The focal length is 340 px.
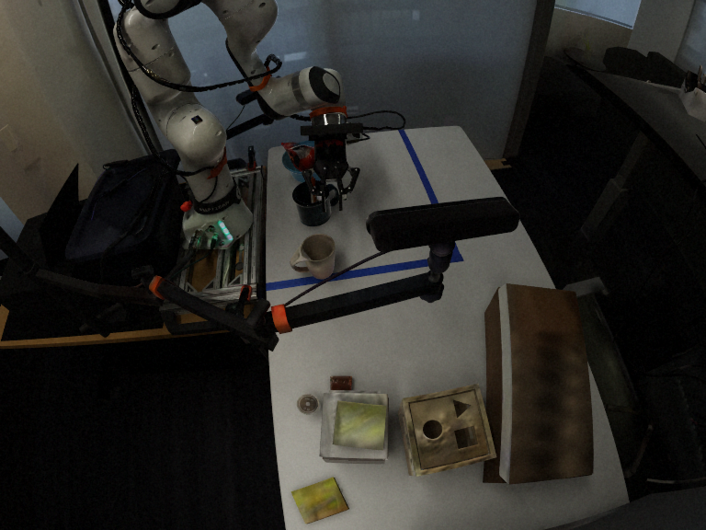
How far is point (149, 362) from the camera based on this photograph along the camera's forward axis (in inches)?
50.94

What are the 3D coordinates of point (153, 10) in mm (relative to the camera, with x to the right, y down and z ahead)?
(-311, -395, 363)

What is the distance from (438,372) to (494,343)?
5.39 inches

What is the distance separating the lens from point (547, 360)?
573mm

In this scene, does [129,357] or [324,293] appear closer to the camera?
[324,293]

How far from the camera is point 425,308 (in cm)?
80.9

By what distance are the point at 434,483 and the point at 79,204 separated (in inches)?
52.06

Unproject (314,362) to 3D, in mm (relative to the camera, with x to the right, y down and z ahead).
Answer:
(-86, 218, 746)

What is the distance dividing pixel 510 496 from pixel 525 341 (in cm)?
33.3

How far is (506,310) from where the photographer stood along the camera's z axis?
64.1cm

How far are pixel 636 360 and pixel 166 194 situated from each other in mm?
2130

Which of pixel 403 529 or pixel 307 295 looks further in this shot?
pixel 307 295

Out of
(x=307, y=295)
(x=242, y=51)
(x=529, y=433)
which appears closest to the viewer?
(x=529, y=433)

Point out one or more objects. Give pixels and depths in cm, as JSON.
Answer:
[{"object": "wooden shape sorter box", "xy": [409, 455], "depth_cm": 54.8}, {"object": "beige cup", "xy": [322, 249], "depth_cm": 86.6}, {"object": "laptop", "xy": [49, 231], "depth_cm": 69.5}, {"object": "cardboard box", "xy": [559, 419], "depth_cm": 50.6}, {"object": "yellow block", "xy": [325, 496], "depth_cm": 56.5}]

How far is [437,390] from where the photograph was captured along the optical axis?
2.273ft

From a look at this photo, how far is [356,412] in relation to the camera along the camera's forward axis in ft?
1.757

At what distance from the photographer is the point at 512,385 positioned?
0.548 meters

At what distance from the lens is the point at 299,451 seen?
63.2cm
